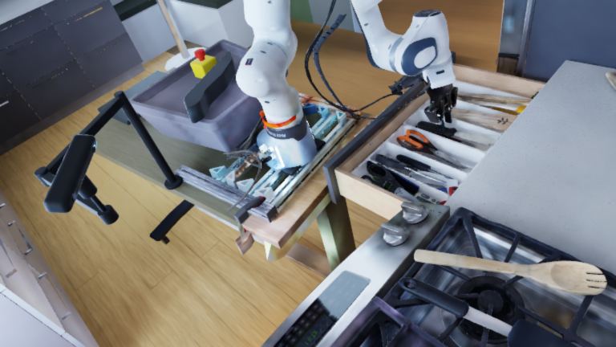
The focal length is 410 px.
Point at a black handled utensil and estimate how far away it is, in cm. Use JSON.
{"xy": [459, 308], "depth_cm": 66.1}
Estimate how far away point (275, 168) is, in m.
1.273
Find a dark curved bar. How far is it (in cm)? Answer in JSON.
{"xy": [198, 104], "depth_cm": 119.7}
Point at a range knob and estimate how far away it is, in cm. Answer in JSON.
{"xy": [411, 212], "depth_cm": 85.9}
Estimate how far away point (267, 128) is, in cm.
122.8
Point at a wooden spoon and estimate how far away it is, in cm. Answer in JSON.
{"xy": [560, 277], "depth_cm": 68.0}
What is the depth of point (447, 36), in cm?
105.8
